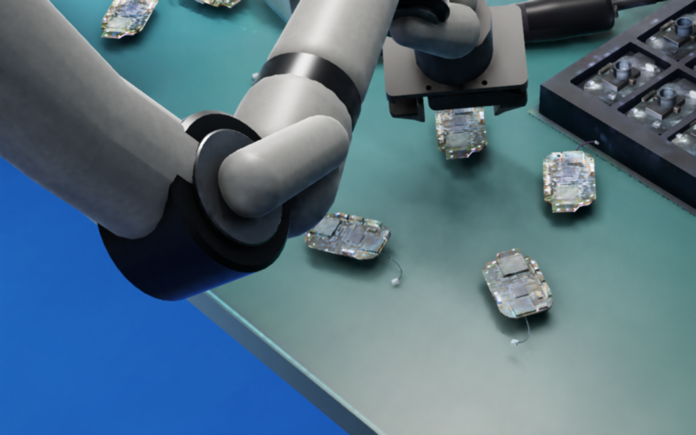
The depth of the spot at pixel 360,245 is 131 cm.
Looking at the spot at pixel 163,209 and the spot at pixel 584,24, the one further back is the spot at pixel 584,24.
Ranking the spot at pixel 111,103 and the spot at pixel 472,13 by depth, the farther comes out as the spot at pixel 472,13.
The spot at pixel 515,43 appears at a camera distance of 128 cm.
